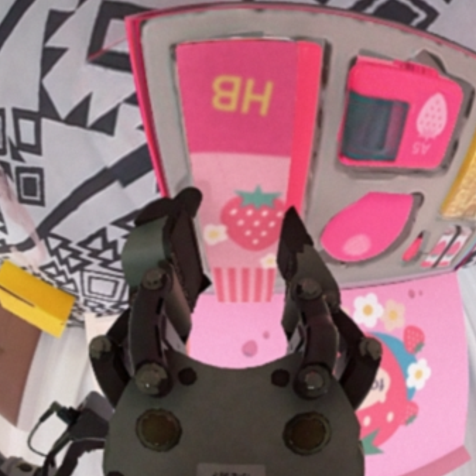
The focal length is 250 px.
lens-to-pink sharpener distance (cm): 11.7
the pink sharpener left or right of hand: right
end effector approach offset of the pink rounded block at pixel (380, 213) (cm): 2.8
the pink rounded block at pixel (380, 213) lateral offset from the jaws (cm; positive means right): +10.3
